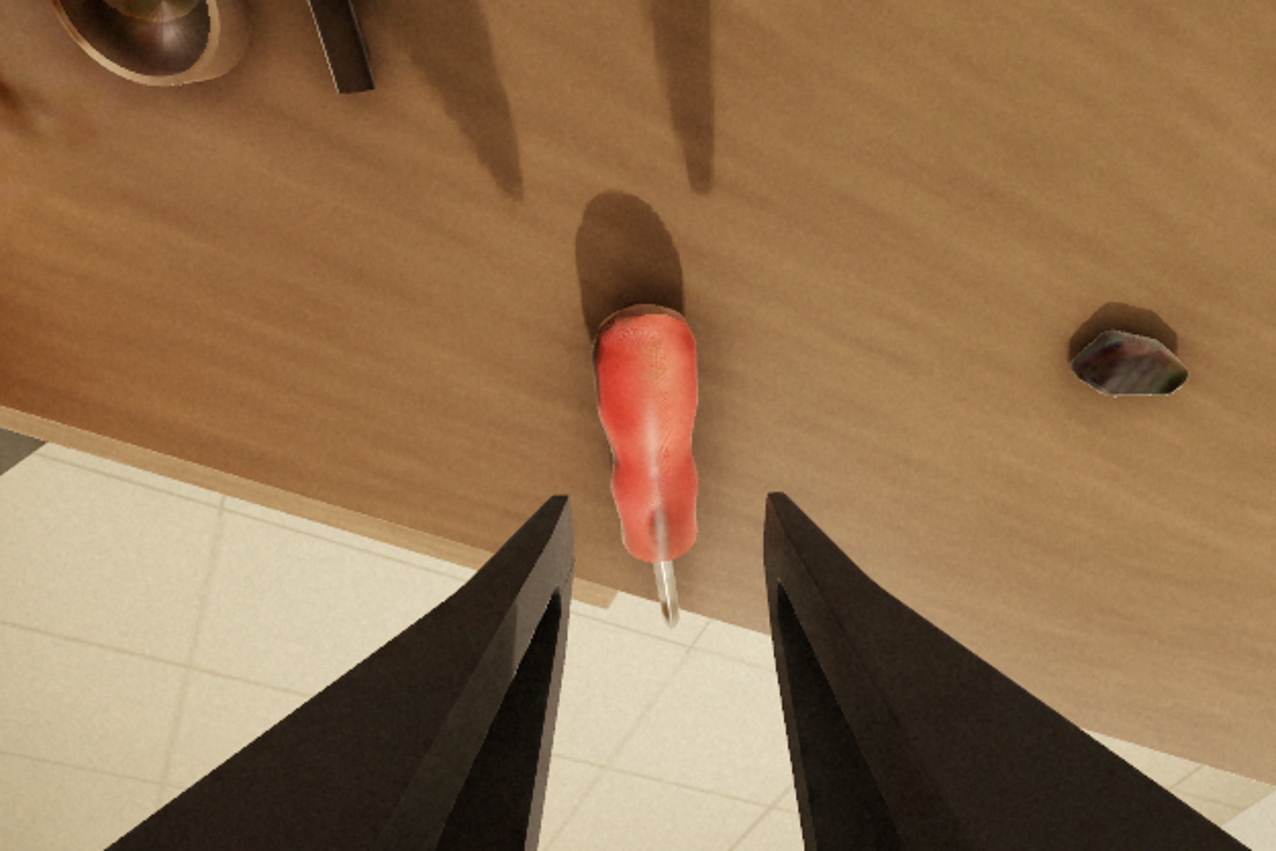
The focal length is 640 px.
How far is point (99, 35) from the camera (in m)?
0.109
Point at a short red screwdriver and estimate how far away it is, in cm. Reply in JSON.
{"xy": [652, 476], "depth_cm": 13.8}
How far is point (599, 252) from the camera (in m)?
0.136
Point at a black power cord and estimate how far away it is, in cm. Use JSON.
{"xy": [346, 33], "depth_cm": 11.0}
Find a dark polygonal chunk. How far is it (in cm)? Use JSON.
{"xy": [1099, 362], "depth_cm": 14.5}
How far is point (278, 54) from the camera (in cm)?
11.6
